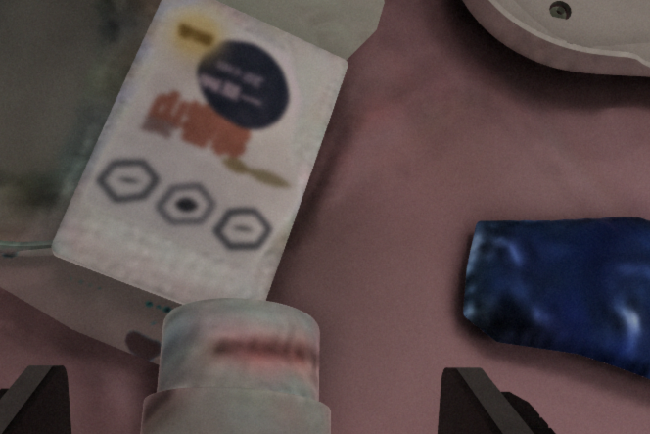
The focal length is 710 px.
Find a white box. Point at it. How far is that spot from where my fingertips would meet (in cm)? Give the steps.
Where the fingertips would meet: pixel (253, 403), depth ≈ 15.2 cm
White box: pixel (211, 77), depth ≈ 24.7 cm
Forward = object depth - fingertip depth = 24.7 - 15.2 = 9.5 cm
Right of the fingertips ≈ -1.2 cm
Down from the fingertips ≈ -9.5 cm
Distance = sqrt(forward^2 + right^2 + down^2) = sqrt(9.5^2 + (-1.2)^2 + (-9.5)^2) = 13.5 cm
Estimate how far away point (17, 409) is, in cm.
12.4
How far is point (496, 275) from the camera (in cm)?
24.1
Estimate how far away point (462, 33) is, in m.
0.275
